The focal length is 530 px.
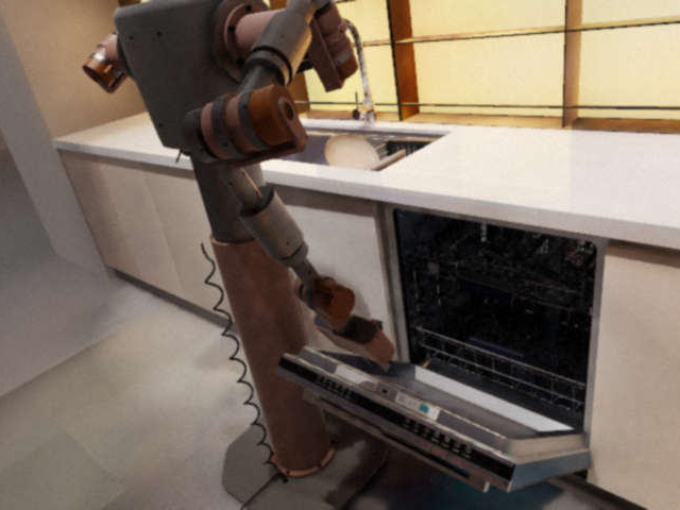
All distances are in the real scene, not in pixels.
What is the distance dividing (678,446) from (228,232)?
1.107 meters

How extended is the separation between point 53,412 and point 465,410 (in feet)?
5.470

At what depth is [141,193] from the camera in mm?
2343

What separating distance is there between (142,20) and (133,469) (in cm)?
141.9

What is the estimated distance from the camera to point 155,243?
2480 mm

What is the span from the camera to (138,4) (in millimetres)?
1045

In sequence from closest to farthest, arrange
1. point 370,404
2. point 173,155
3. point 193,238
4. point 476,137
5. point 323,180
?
point 370,404 → point 323,180 → point 476,137 → point 173,155 → point 193,238

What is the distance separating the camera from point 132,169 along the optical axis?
230.0 cm

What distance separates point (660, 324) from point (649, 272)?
115mm

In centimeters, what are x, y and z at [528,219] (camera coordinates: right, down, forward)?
(40.1, -7.6, 111.4)

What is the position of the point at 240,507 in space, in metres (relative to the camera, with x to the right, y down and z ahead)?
(-0.295, 0.750, 1.568)

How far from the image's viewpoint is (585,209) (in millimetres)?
1045

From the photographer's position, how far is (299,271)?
0.791 m

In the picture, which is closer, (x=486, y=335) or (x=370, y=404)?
(x=370, y=404)

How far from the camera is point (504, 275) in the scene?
1422mm

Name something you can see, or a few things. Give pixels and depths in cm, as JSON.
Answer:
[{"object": "cupboard door", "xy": [126, 183], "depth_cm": 239.8}, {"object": "dishwasher wire rack", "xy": [544, 273], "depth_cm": 146.7}, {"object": "dishwasher door", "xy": [521, 439], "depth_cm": 95.9}, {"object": "sink faucet spout", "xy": [362, 58], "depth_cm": 186.7}]

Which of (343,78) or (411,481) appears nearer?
(343,78)

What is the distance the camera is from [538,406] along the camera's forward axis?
1505 millimetres
